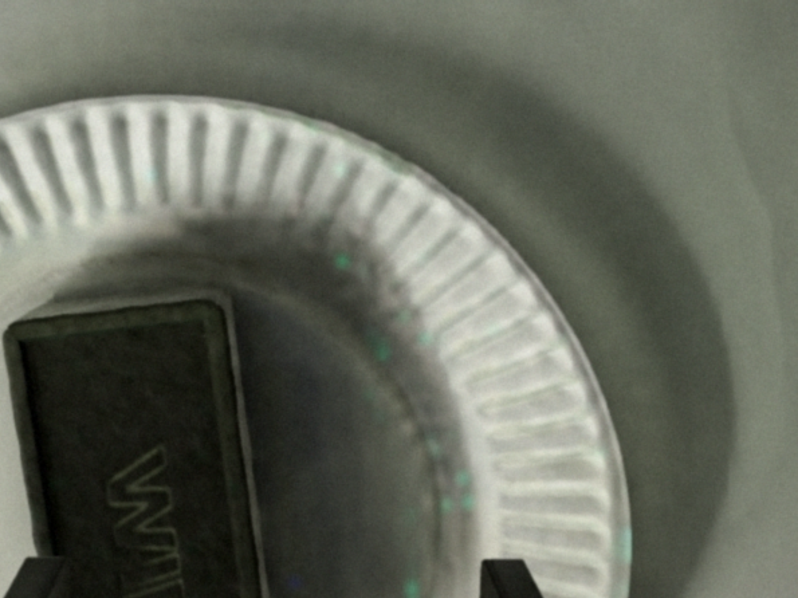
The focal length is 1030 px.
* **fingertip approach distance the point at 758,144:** 8.9 centimeters.
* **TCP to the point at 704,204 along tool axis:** 8.8 centimeters.
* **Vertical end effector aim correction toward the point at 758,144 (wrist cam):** Up.
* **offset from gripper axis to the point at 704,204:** Right by 10.5 centimeters, then up by 5.9 centimeters.
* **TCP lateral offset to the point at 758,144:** Right by 11.7 centimeters.
